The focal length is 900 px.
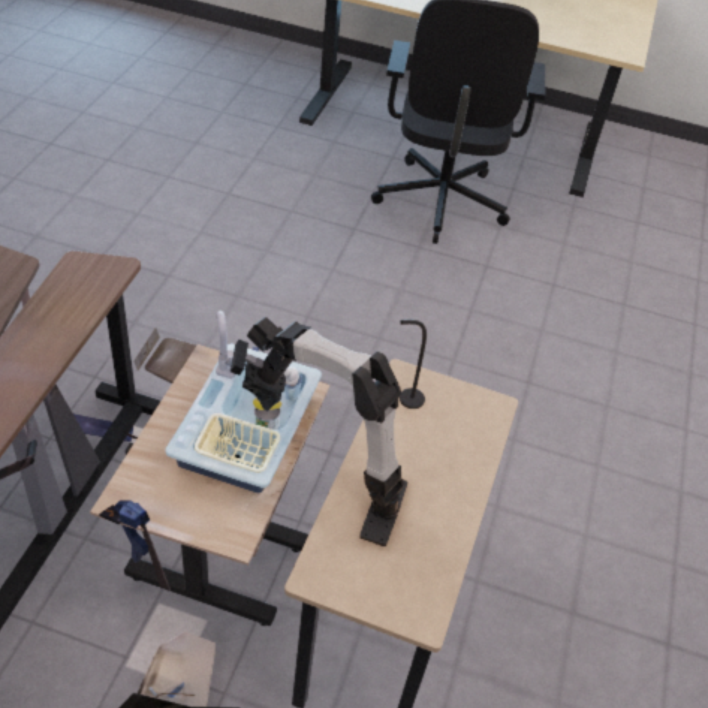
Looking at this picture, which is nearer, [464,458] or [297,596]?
[297,596]

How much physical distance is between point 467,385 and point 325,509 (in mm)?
590

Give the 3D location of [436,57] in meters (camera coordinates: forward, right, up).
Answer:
(3.449, 0.315, 1.134)

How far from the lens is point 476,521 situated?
2249 mm

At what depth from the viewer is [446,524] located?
2.235 metres

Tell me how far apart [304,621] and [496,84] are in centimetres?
224.9

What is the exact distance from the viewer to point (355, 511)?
88.10 inches

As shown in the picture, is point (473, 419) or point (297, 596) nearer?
point (297, 596)

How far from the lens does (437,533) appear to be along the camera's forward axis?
7.267 ft

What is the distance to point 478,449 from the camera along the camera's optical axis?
2405 millimetres

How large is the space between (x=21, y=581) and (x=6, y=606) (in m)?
0.086

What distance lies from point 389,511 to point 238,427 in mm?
429

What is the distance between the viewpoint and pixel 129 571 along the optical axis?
273.9 centimetres

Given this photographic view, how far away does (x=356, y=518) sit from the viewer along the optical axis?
7.294 ft

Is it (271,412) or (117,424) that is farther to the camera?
(117,424)

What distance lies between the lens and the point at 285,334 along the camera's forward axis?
2058 mm

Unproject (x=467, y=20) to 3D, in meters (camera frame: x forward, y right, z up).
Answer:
(3.296, 0.416, 1.221)
